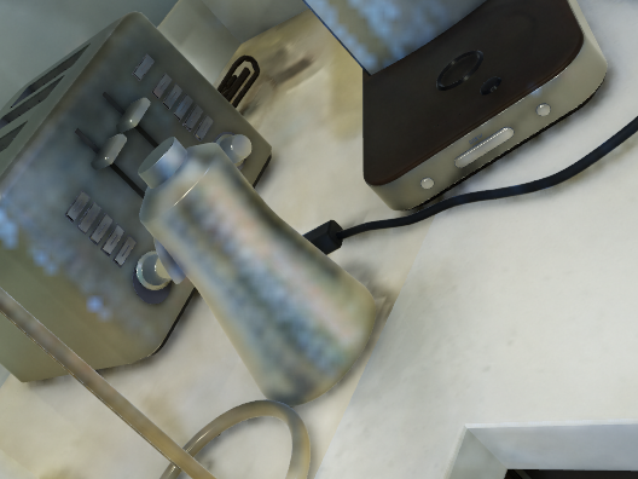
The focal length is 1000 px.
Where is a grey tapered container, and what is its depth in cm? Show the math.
Pixel: (196, 235)
Edge pixels: (140, 166), (346, 373)
Apparent span = √((346 - 140)² + (373 - 166)²) = 292 px
True span ≈ 17.8 cm
Depth = focal length × true span / apparent span = 1000 × 17.8 / 292 = 61.0 cm
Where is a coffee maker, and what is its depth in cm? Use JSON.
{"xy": [493, 76], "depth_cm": 67.3}
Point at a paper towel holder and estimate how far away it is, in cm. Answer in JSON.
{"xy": [36, 332], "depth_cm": 55.3}
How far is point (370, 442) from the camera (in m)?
0.55
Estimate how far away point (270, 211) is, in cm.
62.9
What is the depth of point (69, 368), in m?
0.56
